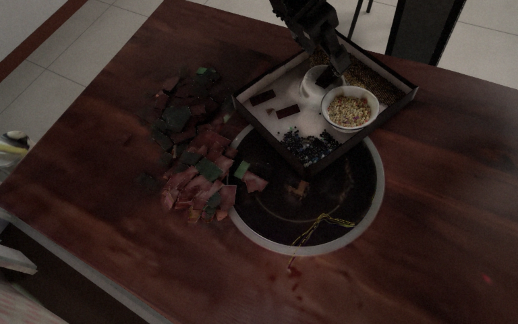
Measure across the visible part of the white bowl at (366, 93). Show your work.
True size ≈ 11.4 cm
Edge pixels: (325, 120), (374, 95)
Size in the image = √((374 − 325)² + (120 − 95)²) = 55 px
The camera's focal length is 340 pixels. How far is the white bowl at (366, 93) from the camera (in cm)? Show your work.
Distance from the camera = focal length × true size ÷ size in the image = 340 × 11.4 ÷ 55 = 70.5 cm
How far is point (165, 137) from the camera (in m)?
0.756
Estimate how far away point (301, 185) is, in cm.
66.5
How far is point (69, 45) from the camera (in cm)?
211.6
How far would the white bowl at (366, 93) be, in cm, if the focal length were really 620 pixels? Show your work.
Distance from the camera = focal length × true size ÷ size in the image = 620 × 11.4 ÷ 55 = 128.5 cm
